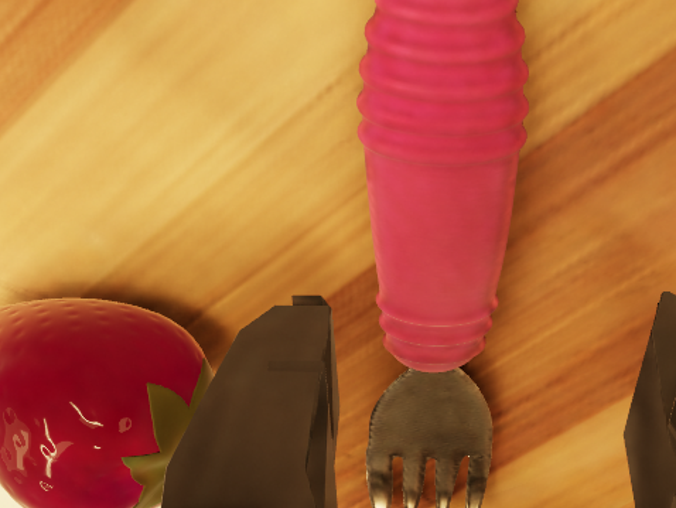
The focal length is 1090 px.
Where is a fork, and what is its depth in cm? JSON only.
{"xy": [444, 91], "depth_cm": 14.6}
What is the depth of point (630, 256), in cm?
18.7
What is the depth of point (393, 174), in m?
0.16
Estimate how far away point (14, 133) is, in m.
0.17
